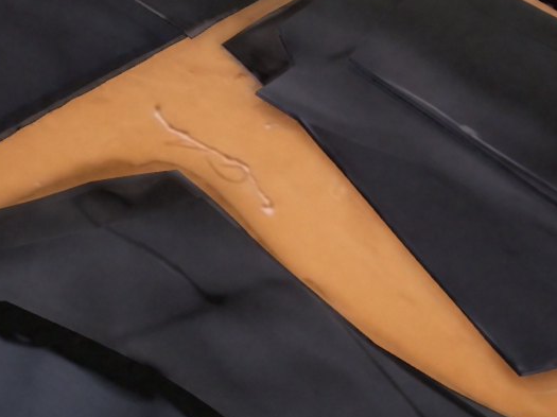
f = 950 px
I need to know: is the surface at (x=295, y=105) nearer the camera than the surface at (x=87, y=177) is?
Answer: No.
what is the distance from camera to the surface at (x=472, y=137) minus the distance to the surface at (x=272, y=209)
Answer: 89 millimetres.
Work out how far the surface at (x=107, y=110) is from the camera's viewpoint.
Answer: 522 millimetres.
